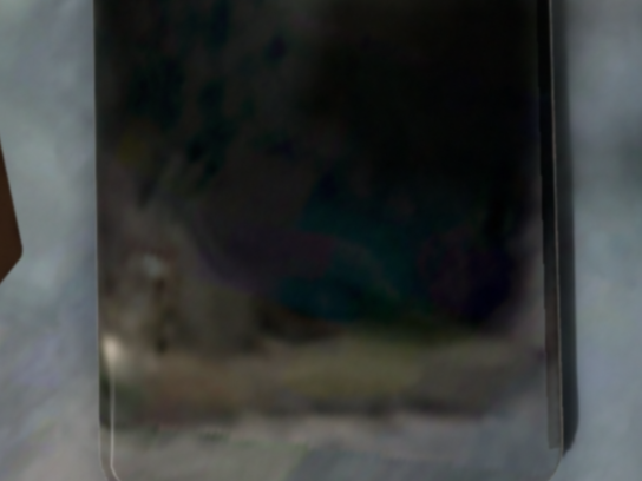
The spot at (92,104) is on the left or the right of the end effector?
Left.
Project the fingertip-to-smartphone seen at (366,173) vector onto the approach axis: how long is it?
4.1cm.
Horizontal and vertical move so the jaws point at the smartphone seen at (366,173)?
Left by 0.3cm and down by 2.4cm.
Give the horizontal offset in the image from the fingertips to the spot at (414,17).
Right by 0.5cm.
After a 8cm push forward along its pointing axis, is the end effector still shy of the spot at (92,104)? True or false?
False.
